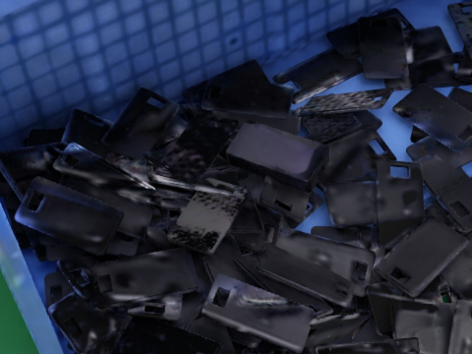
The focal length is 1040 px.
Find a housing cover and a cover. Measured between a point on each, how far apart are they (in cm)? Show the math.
Housing cover: pixel (164, 277), depth ≈ 68.5 cm
Cover: pixel (255, 322), depth ≈ 66.2 cm
Difference across the image ≈ 6.3 cm
Depth difference = 68.5 − 66.2 = 2.3 cm
Straight-line distance = √(difference across the image² + depth difference²) = √(6.3² + 2.3²) = 6.7 cm
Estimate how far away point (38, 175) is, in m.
0.74
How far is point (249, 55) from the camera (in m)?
0.84
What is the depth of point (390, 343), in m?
0.69
